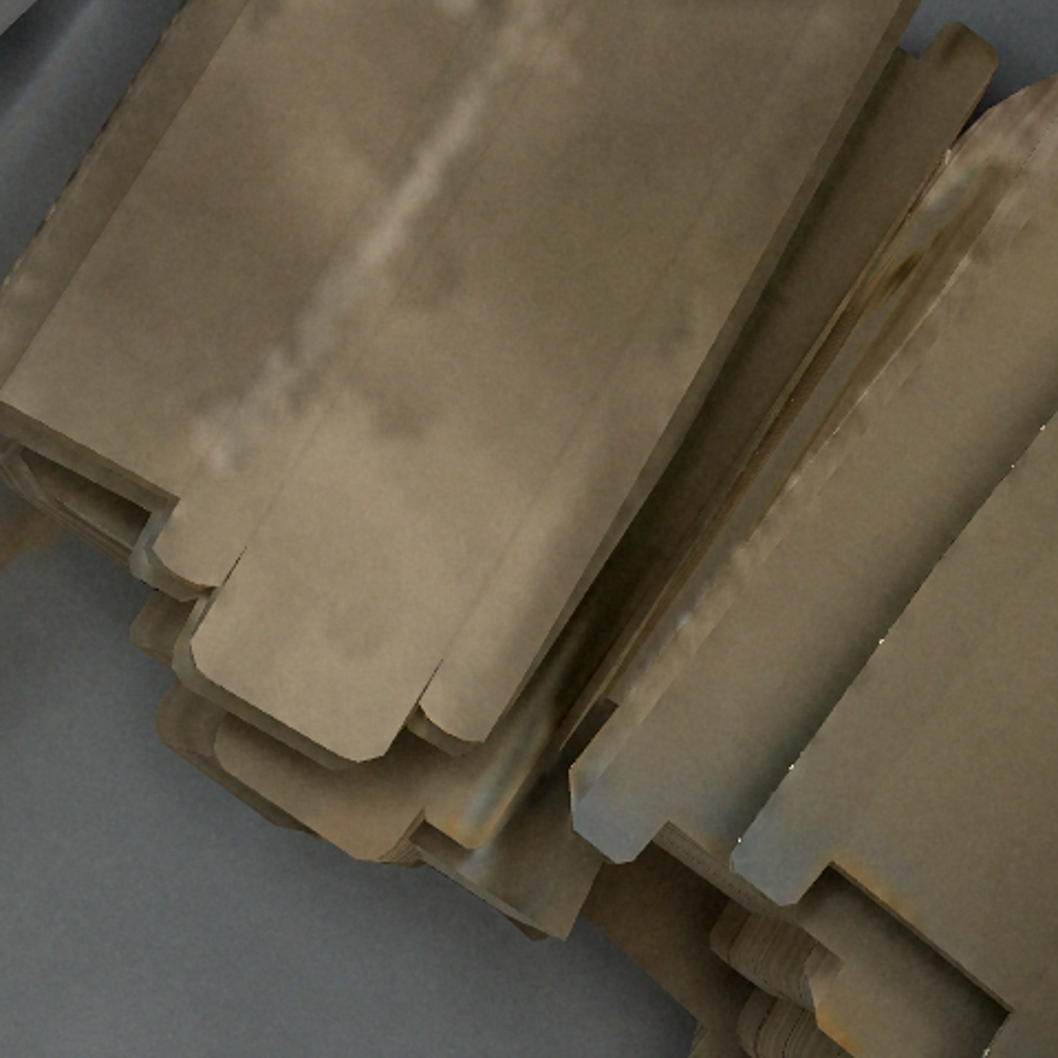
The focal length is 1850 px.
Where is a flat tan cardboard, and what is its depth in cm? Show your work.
Position in the image: (534, 287)
Opposite edges: (134, 100), (675, 409)
Apparent size = √((675 - 134)² + (409 - 100)²) = 623 px
Real size ≈ 7.6 cm
Distance = focal length · real size / apparent size = 1850 · 7.6 / 623 = 22.6 cm
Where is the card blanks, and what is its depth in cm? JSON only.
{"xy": [166, 585], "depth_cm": 21.6}
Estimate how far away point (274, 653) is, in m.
0.211
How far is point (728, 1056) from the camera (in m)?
0.262
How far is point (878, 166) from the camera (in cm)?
23.6
